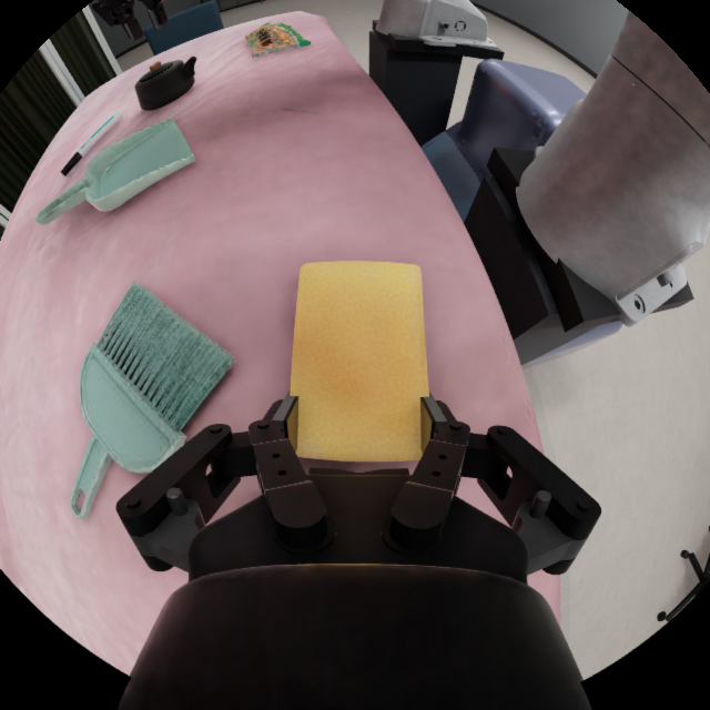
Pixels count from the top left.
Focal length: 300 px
- What's nearer the camera in this picture, the green brush at (179, 367) or the green dustpan at (165, 155)?
- The green brush.
- Estimate the real-world distance between the black container at (165, 88) and the yellow sponge at (347, 323).
- 47.9 cm.
- Check whether the distance from the camera to the black container at (165, 88) is below 60 cm. Reply YES or NO.
- YES.
- Which of the two, the yellow sponge at (347, 323) or the spot at (480, 170), is further from the camera?
- The spot at (480, 170).
- From this vantage point, how far off is the spot at (667, 298)?
- 16.4 cm.
- Please report the distance between the lens and the spot at (84, 514).
- 14.8 cm.
- hey which is further back, the spot at (145, 438) or the spot at (387, 515)
- The spot at (145, 438).
